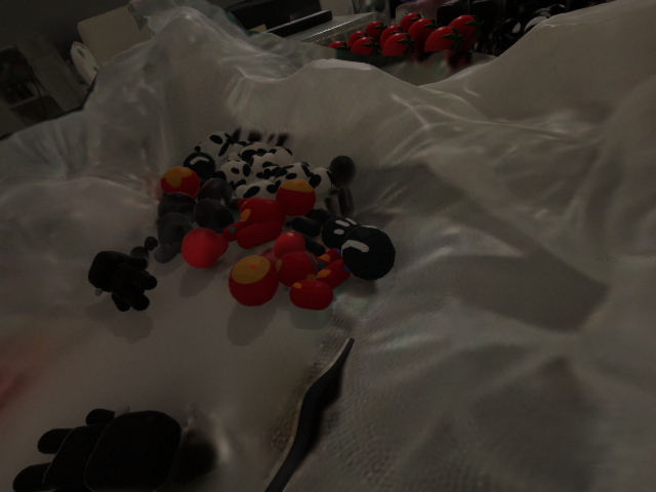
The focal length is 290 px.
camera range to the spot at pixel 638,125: 112 mm.
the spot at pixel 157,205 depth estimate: 190 mm.
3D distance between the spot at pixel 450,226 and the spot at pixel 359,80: 114 mm.
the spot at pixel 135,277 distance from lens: 137 mm.
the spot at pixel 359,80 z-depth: 172 mm.
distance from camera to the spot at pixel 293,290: 118 mm.
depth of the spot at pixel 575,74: 134 mm.
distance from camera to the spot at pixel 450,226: 107 mm.
